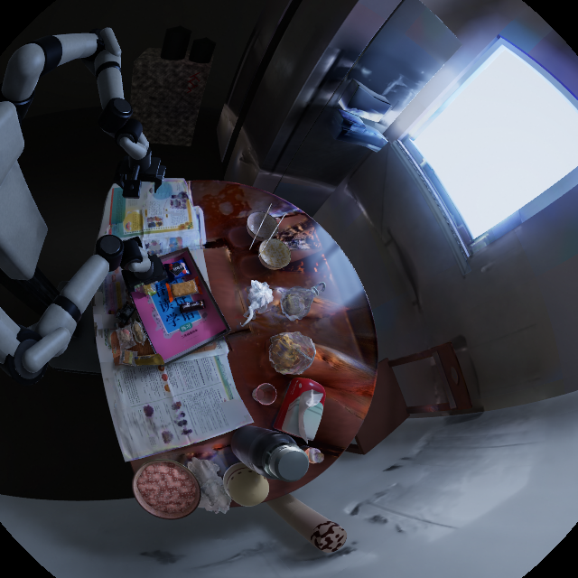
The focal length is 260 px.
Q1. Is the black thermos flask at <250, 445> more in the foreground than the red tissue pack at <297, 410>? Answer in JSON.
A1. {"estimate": true}

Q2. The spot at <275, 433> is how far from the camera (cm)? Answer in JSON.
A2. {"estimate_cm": 49.2}

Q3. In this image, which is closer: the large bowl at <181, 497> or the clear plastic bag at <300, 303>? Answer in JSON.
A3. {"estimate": "large bowl"}

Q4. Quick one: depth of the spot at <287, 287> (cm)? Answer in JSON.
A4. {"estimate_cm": 91.7}

